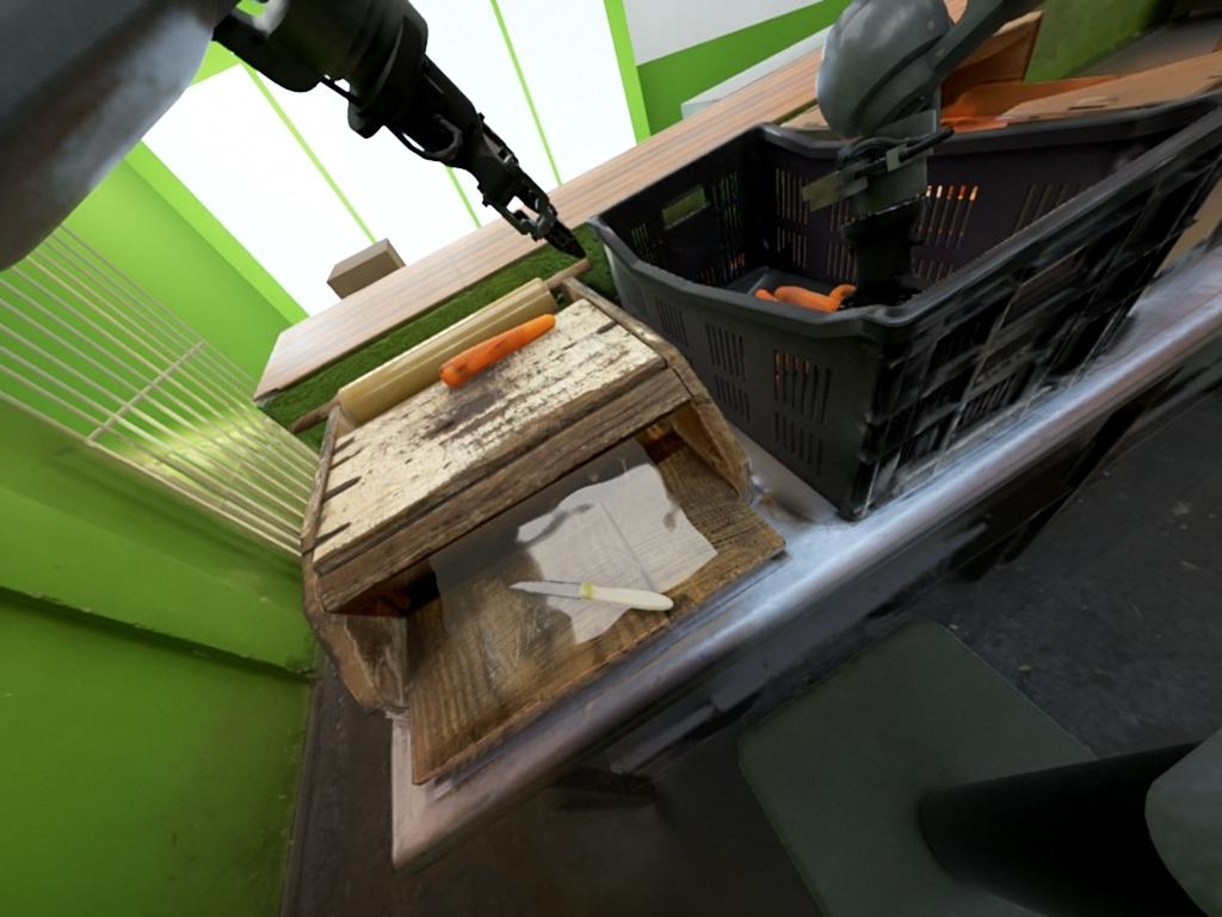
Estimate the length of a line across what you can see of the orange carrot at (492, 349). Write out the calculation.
Actual span ≈ 18.5 cm
Edge pixels: (442, 379), (551, 315)
Span in pixels = √((551 − 442)² + (379 − 315)²) = 126 px
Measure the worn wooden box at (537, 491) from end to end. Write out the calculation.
Actual span ≈ 49.3 cm
Edge pixels: (315, 636), (702, 385)
Span in pixels = √((702 − 315)² + (636 − 385)²) = 461 px
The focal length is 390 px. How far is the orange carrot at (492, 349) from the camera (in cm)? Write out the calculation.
Depth = focal length × actual span ÷ span in pixels = 390 × 18.5 ÷ 126 = 57.3 cm
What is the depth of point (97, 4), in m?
0.120
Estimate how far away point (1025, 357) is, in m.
0.380
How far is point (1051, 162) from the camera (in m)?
0.403
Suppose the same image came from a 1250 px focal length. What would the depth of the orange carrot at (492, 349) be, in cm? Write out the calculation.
Depth = focal length × actual span ÷ span in pixels = 1250 × 18.5 ÷ 126 = 183.5 cm
